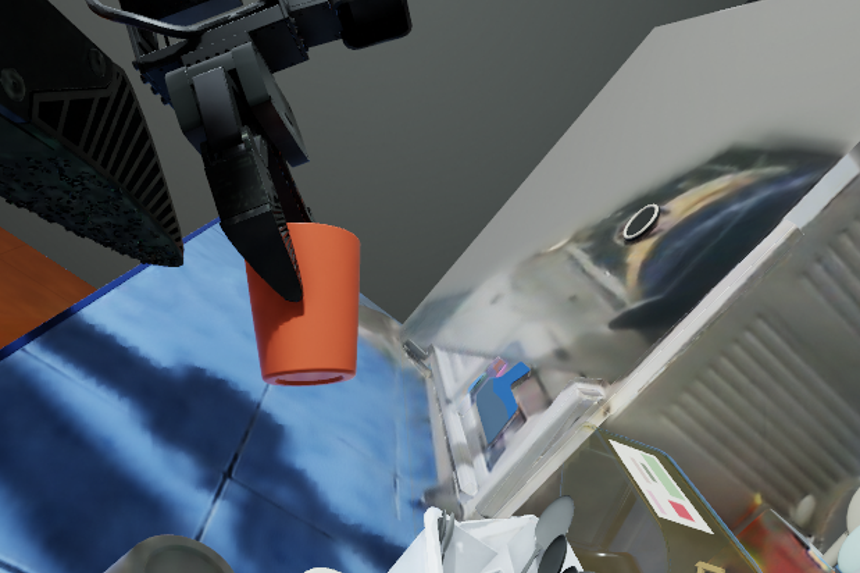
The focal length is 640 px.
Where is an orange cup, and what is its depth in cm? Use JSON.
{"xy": [288, 342], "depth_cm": 35.5}
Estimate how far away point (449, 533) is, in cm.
58.8
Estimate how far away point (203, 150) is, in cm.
34.0
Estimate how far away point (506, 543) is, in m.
0.630
